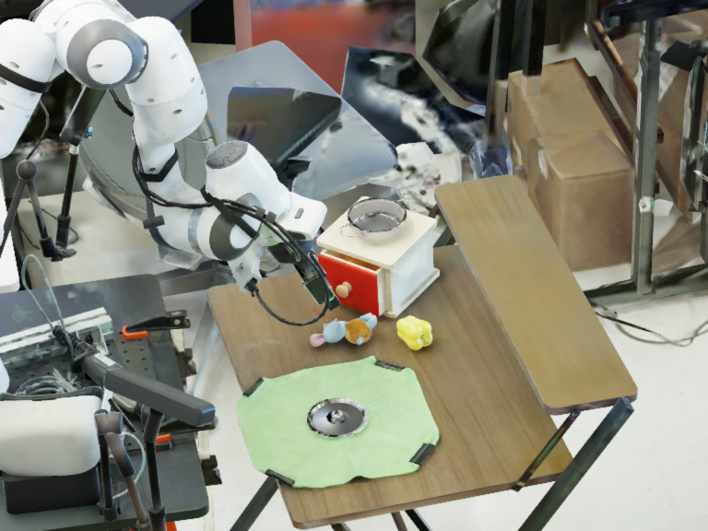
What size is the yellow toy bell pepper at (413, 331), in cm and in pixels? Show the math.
Physical span ≈ 4.8 cm
Edge pixels: (404, 341), (425, 320)
Span in the image = √((425 − 404)² + (341 − 320)²) = 30 px
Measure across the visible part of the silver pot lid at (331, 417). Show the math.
Physical span ≈ 9.9 cm
Edge pixels: (306, 417), (368, 417)
Span in the image = 368 − 306 = 62 px
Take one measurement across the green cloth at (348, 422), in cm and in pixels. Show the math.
Physical span ≈ 29.8 cm
Edge pixels: (245, 442), (428, 407)
Span in the image = √((428 − 245)² + (442 − 407)²) = 186 px
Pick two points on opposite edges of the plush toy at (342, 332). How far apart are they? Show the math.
Physical span ≈ 10.6 cm
Edge pixels: (309, 338), (373, 327)
Span in the image = √((373 − 309)² + (338 − 327)²) = 65 px
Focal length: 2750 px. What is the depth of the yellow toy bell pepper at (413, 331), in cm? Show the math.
Distance from the camera = focal length × physical span / span in the image = 2750 × 4.8 / 30 = 440.0 cm
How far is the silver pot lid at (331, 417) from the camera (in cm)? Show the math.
Distance from the camera = focal length × physical span / span in the image = 2750 × 9.9 / 62 = 439.1 cm
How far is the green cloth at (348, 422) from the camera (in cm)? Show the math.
Distance from the camera = focal length × physical span / span in the image = 2750 × 29.8 / 186 = 440.6 cm
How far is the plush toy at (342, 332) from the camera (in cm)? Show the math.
Distance from the camera = focal length × physical span / span in the image = 2750 × 10.6 / 65 = 448.5 cm
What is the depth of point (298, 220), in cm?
426.7
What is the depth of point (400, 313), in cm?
456.9
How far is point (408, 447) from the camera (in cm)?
427.8
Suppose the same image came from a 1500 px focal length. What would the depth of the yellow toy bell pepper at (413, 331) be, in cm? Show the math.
Distance from the camera = focal length × physical span / span in the image = 1500 × 4.8 / 30 = 240.0 cm
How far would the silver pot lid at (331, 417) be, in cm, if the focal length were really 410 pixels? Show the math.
Distance from the camera = focal length × physical span / span in the image = 410 × 9.9 / 62 = 65.5 cm
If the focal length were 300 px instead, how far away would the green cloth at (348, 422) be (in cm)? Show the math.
Distance from the camera = focal length × physical span / span in the image = 300 × 29.8 / 186 = 48.1 cm
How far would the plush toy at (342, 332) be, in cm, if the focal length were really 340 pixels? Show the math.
Distance from the camera = focal length × physical span / span in the image = 340 × 10.6 / 65 = 55.4 cm
